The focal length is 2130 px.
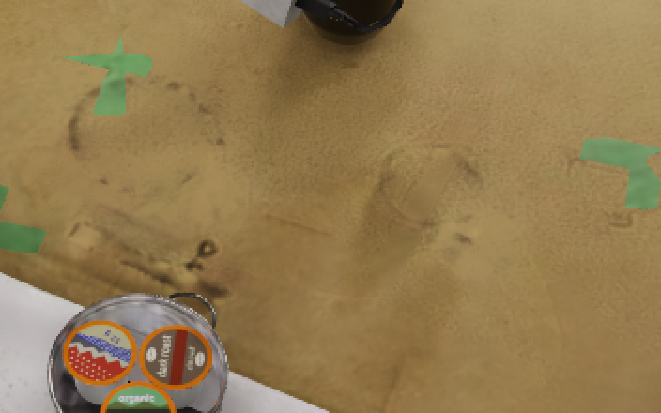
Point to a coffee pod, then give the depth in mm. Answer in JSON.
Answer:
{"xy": [96, 372], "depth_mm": 1438}

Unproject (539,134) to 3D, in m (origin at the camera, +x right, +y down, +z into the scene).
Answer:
(0.159, -0.055, 1.624)

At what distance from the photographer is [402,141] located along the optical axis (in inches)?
63.51

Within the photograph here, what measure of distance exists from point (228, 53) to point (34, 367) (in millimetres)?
307

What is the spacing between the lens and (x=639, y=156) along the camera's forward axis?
161.9cm

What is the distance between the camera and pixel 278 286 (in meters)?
1.539

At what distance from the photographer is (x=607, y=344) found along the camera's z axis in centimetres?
152.9

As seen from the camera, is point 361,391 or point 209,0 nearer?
point 361,391

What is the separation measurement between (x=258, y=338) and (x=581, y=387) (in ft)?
0.760

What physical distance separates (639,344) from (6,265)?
45.9cm

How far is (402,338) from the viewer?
1.522m

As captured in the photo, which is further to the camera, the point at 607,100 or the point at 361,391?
the point at 607,100

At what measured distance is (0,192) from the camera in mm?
1567

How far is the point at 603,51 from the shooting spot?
1670mm

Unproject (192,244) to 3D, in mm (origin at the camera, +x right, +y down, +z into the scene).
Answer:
(-100, 28, 1553)

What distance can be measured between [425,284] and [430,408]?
10.1 cm

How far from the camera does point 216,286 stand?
60.46 inches
